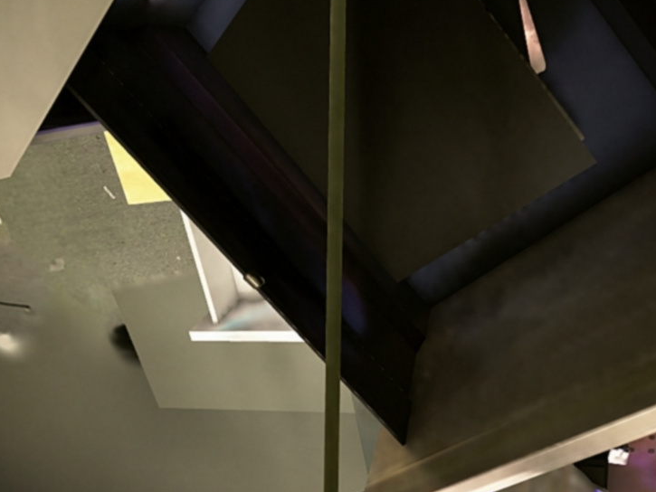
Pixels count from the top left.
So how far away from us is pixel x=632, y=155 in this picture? About 44.0 cm
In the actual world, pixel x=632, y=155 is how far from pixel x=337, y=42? About 45.2 cm
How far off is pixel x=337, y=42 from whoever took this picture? About 9.3 cm
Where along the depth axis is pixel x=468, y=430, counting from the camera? About 31.6 cm
